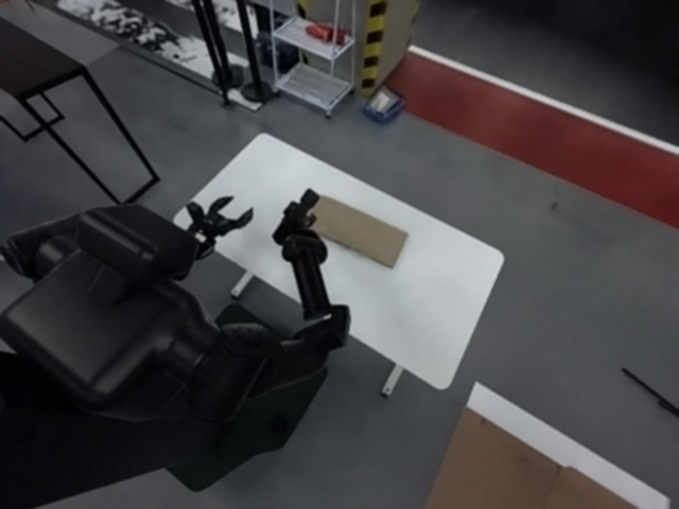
Less than 6 m between the lens and the container at column 383, row 113? Yes
Which sits in front relative to the camera, pixel column 334, row 498 or the rack at column 309, row 89? Tell me briefly. The nearer one is pixel column 334, row 498.
Which is nearer to us in this shot, pixel column 288, row 123 or pixel column 1, row 58? Tell me briefly. It's pixel column 1, row 58.
camera to pixel column 195, row 334 longer than camera to the post at column 249, row 47? No
Give me the depth of pixel column 309, row 98. [m] Tell me briefly. That's 2.72 m.
i need the depth for pixel column 499, row 459
[m] Tell me briefly. 1.63 m.
